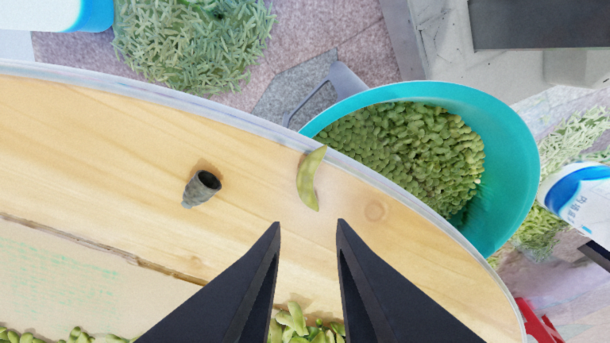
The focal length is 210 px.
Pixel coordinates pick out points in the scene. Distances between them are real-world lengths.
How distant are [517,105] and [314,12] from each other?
0.862 metres

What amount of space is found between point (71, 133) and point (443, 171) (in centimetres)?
41.2

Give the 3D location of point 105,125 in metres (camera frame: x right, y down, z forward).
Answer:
(-0.131, -0.031, 0.137)

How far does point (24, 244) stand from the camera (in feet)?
0.630

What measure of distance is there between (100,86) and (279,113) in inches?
30.25

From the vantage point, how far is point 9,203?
0.570ft

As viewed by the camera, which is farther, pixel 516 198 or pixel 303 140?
pixel 516 198

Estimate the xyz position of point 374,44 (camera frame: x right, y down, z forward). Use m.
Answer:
(0.246, -0.449, 0.740)

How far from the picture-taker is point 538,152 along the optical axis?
24.6 cm

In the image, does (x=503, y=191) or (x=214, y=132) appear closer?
(x=214, y=132)

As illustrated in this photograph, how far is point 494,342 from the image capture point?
26.6cm

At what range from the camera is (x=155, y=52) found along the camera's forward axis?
29.06 inches

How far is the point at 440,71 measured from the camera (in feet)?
1.861

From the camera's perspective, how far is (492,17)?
1.470ft

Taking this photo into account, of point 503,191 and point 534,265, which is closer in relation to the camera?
point 503,191

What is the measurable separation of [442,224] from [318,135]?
207 mm

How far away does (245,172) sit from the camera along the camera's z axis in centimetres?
15.2
